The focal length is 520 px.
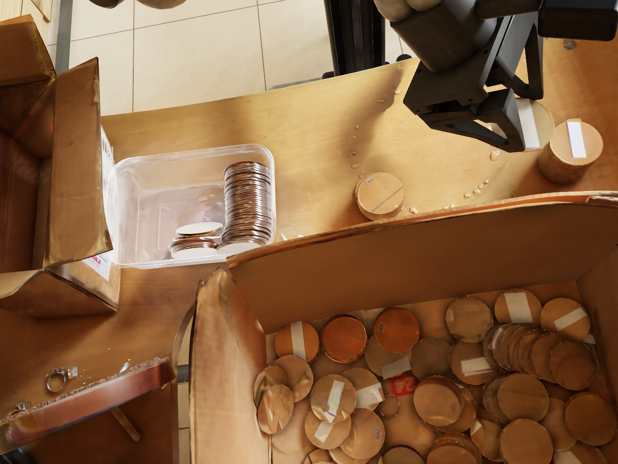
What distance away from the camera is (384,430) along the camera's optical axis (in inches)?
21.16

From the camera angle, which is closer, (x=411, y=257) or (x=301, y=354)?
(x=411, y=257)

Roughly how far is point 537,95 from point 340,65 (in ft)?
2.01

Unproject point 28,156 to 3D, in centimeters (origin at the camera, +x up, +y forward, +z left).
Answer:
(9.0, 62.5, 33.6)

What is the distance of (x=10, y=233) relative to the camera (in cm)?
57.4

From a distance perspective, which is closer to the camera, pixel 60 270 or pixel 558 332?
pixel 60 270

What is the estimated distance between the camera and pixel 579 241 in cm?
47.1

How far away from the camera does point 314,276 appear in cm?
49.6

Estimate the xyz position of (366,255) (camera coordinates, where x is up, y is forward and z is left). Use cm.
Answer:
(-2.2, 47.5, -5.2)

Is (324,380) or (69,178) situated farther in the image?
(324,380)

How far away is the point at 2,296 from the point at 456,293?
17.06 inches

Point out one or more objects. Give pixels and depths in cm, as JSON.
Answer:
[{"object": "orange-brown disc", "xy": [393, 332], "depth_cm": 57.1}, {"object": "brown disc", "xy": [365, 383], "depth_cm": 55.9}]

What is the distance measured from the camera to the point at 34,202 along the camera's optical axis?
626mm

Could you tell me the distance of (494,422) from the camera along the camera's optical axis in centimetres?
52.7

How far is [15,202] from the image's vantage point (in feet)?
1.94

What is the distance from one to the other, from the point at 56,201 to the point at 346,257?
262 mm

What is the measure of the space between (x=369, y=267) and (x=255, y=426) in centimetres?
19.8

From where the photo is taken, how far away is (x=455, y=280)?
541 millimetres
